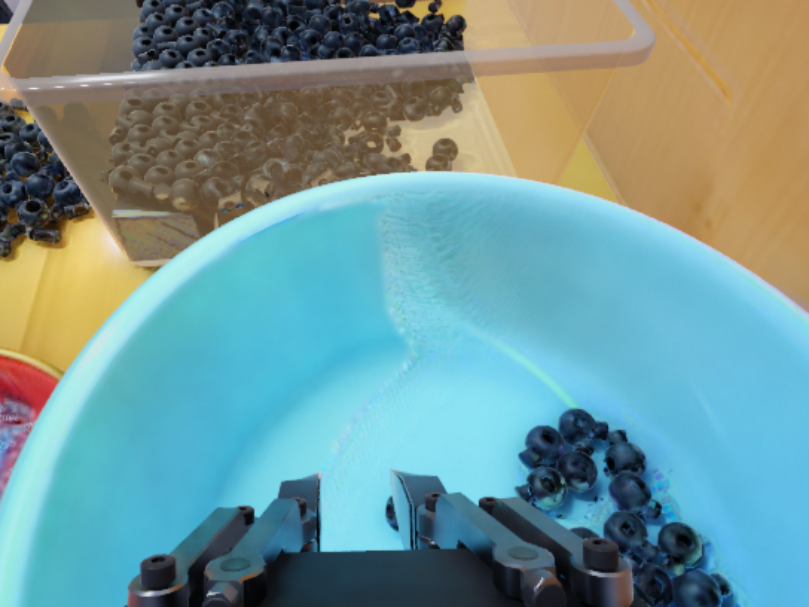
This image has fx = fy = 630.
Is the gripper currently to the right of the small dark ball seen at (628, 496), so that it must move left? no
does the gripper need to shift right to line up with the spot at (266, 348) no
How close are the fingertips to the spot at (726, 583), distance-wise? approx 0.158 m
In a straight line, how far is the spot at (774, 342) from the fingertips? Looks like 0.172 m.
After going 0.03 m forward, am I still short of the small dark ball seen at (628, 496)? yes
Should the arm shift up or down, in the image from its camera, to be aimed at the small dark ball seen at (628, 496)? That's a move down.
